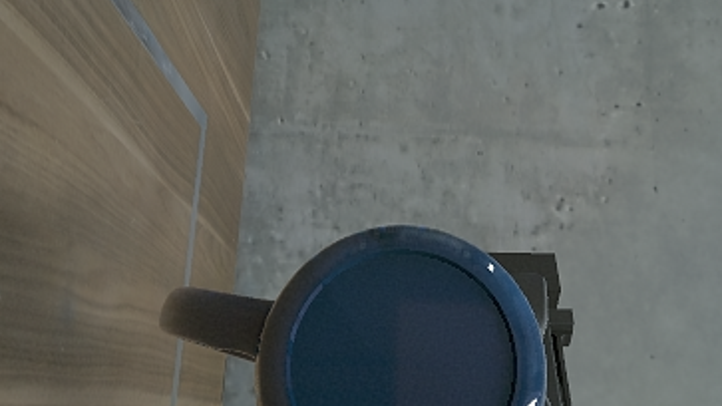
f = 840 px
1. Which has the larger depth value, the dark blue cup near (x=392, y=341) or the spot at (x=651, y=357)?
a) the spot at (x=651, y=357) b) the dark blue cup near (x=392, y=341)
a
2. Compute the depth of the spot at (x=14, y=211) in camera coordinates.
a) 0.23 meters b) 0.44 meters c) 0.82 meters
b
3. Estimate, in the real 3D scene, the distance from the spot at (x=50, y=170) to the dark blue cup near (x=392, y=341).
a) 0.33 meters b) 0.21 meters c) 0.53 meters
a
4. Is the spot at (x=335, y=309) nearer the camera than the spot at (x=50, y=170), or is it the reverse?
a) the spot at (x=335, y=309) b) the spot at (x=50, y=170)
a
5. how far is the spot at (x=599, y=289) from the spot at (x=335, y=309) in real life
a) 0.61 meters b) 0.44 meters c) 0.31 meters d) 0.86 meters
d
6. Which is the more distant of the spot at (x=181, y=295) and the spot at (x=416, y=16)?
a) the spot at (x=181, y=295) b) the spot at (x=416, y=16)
b
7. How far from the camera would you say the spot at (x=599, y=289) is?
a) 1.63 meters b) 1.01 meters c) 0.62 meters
b
